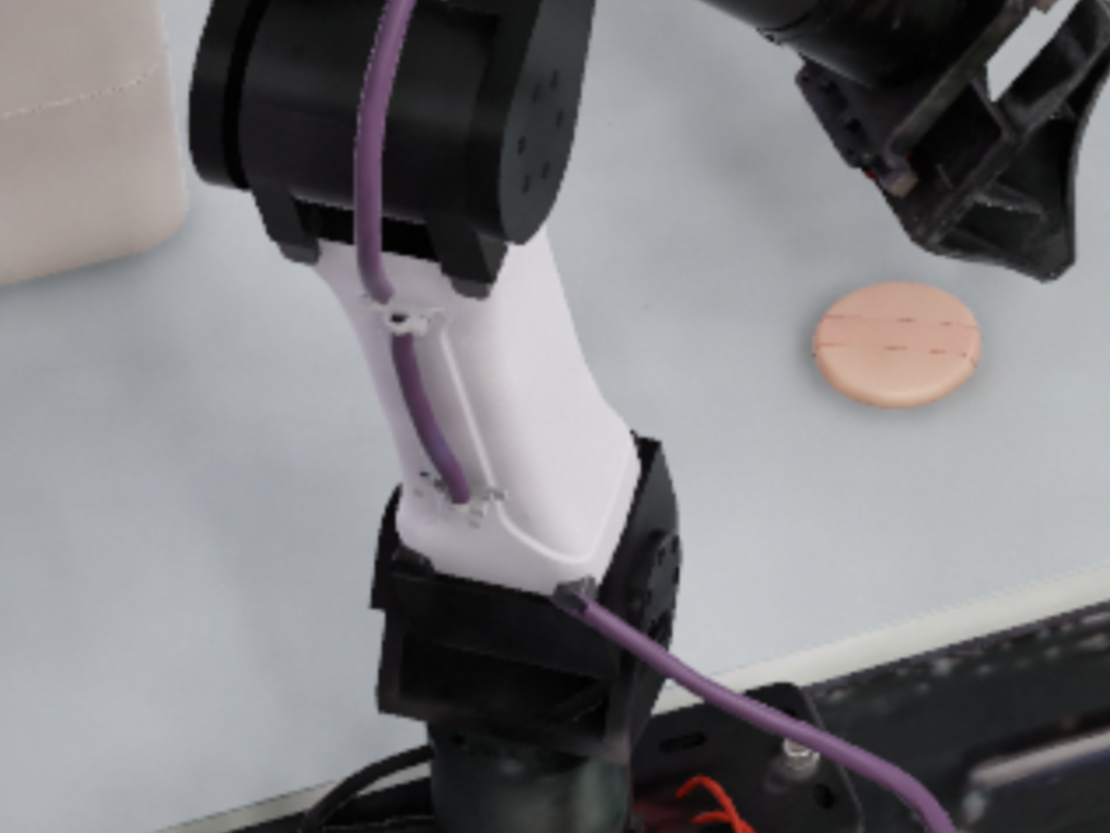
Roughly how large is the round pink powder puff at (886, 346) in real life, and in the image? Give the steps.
Real size ≈ 5.8 cm
Opposite edges: (813, 346), (980, 346)
Size in the image = 980 - 813 = 167 px
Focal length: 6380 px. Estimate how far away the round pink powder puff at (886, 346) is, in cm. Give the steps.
Distance = focal length · real size / size in the image = 6380 · 5.8 / 167 = 221.6 cm
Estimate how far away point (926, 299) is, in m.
2.230
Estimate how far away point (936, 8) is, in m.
2.078
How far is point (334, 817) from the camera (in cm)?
202.0
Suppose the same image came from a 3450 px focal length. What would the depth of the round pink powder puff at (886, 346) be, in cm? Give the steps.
Distance = focal length · real size / size in the image = 3450 · 5.8 / 167 = 119.8 cm
